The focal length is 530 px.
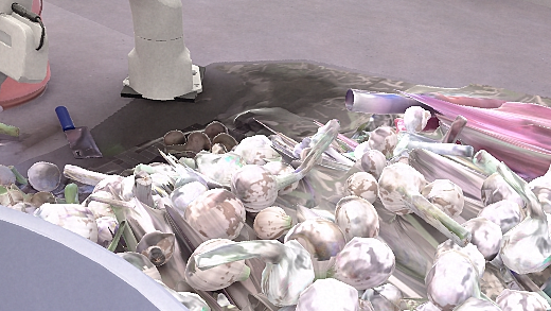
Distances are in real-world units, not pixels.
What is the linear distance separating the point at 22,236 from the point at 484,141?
58.3 centimetres

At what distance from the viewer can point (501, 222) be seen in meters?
0.488

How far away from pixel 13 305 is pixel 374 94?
1.763 ft

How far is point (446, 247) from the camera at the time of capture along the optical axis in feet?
1.509

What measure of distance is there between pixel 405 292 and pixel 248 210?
181 mm

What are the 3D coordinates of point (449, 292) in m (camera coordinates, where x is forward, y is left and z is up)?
(0.393, -0.136, -0.106)

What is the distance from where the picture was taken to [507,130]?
2.526ft

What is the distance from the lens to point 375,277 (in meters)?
0.434

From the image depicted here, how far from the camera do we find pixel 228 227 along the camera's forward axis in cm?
52.3

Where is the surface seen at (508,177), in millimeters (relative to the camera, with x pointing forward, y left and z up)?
(466, -216, -20)

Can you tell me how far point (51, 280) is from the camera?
0.964 ft

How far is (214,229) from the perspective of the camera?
0.521 metres

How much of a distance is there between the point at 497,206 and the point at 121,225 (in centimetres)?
36.5

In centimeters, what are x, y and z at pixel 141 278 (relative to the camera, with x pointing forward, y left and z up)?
(25.8, 6.1, -5.8)

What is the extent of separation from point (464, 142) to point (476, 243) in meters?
0.270

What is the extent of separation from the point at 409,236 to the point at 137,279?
348 mm

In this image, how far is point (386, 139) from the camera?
2.040ft

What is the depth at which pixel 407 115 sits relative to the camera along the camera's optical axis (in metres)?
0.728
